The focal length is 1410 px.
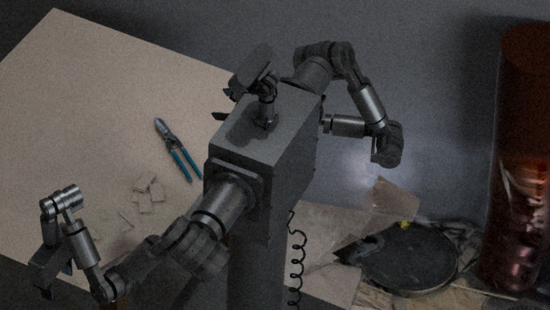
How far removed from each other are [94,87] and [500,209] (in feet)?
4.563

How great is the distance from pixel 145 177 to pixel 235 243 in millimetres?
464

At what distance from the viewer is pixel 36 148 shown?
4.132 metres

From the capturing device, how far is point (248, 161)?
133.17 inches

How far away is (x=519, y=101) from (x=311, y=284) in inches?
40.42

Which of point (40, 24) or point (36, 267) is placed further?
point (40, 24)

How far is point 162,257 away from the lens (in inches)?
131.98

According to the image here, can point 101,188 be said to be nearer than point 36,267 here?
No

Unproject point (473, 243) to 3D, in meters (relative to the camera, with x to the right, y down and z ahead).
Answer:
(0.700, 0.312, 4.983)

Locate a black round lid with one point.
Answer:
(399, 257)

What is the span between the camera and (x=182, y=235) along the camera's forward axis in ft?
10.663

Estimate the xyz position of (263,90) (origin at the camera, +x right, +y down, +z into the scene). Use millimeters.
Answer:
(-26, -152, 3361)

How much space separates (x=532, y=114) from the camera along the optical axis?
4.291 m

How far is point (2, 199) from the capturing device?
3.964m

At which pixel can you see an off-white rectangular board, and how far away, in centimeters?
(145, 177), 406.2 centimeters

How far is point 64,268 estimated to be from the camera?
11.933 ft

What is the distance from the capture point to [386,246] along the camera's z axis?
4.948 m

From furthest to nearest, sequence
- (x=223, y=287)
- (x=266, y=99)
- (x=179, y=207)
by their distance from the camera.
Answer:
(x=223, y=287) → (x=179, y=207) → (x=266, y=99)

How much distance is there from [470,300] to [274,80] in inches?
67.99

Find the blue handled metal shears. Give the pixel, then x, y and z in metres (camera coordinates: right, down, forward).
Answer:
(167, 137), at (-0.316, -0.052, 4.169)
